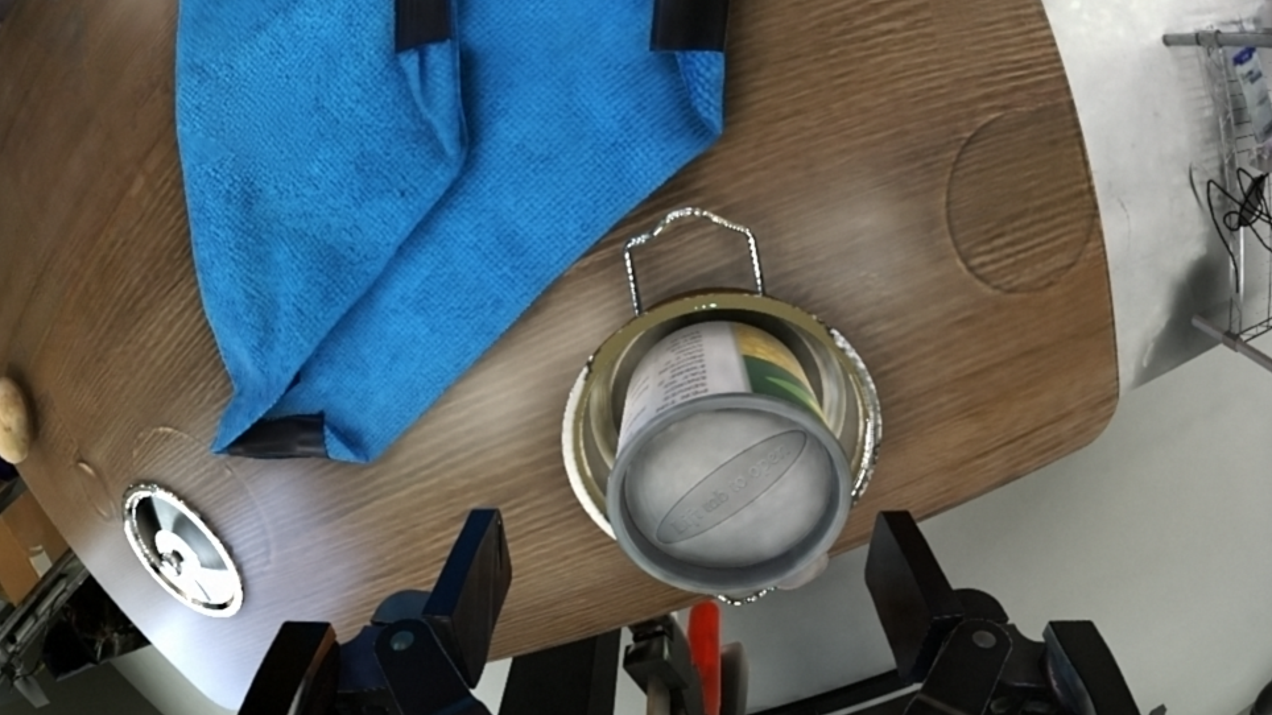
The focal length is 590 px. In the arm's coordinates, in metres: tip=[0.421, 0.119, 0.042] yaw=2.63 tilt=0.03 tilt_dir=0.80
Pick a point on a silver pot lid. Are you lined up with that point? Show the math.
Silver pot lid: pixel (169, 537)
Spot straight below the gripper: (684, 483)
Offset right in the image ≈ -0.287 m
Offset up in the image ≈ -0.085 m
Image right, in the arm's axes = (cos(yaw), sin(yaw)) = (cos(2.63), sin(2.63)) = (-0.872, 0.490)
Image up, in the arm's axes = (-sin(yaw), cos(yaw)) = (-0.490, -0.872)
Move = offset right · image right + offset up · image up = -0.287 · (-0.872, 0.490) + (-0.085) · (-0.490, -0.872) = (0.292, -0.067) m
New position = tip + move = (0.421, 0.119) + (0.292, -0.067) = (0.713, 0.052) m
Length of the move = √(0.292² + (-0.067)²) = 0.300 m
Lined up (within 0.02 m)? 0.300 ≥ 0.02, so no
